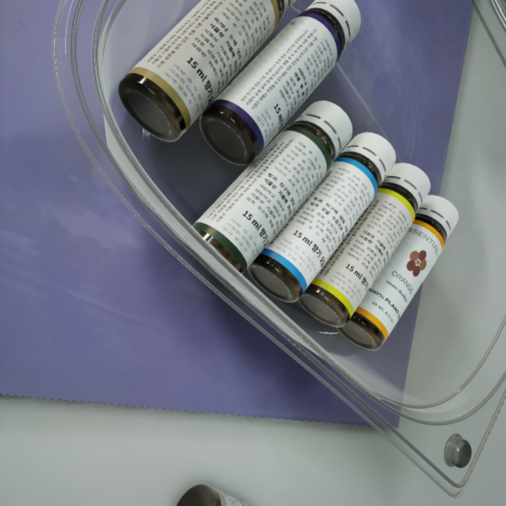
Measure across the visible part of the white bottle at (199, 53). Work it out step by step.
Real size ≈ 2.3 cm
Endpoints: (172, 29), (230, 80)
Apparent size = √((230 - 172)² + (80 - 29)²) = 77 px
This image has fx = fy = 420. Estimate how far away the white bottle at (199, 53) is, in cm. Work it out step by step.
Depth = focal length × real size / apparent size = 420 × 2.3 / 77 = 12.5 cm
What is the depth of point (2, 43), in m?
0.122
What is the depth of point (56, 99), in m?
0.130
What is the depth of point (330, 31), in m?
0.153
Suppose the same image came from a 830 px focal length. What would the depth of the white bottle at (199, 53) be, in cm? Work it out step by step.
Depth = focal length × real size / apparent size = 830 × 2.3 / 77 = 24.8 cm
